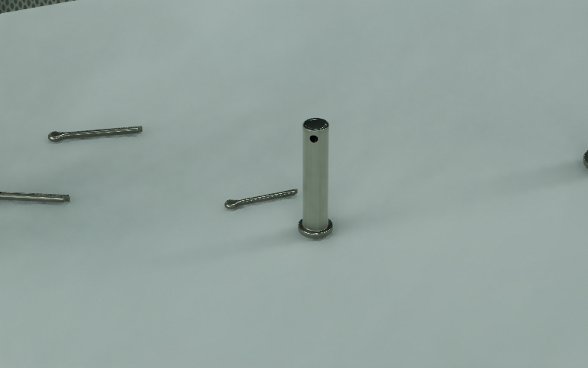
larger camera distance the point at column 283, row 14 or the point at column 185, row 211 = the point at column 283, row 14
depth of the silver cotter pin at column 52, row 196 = 970mm
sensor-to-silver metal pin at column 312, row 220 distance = 938mm
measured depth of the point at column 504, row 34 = 1138mm
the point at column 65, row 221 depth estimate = 958mm
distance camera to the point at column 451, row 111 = 1055mm
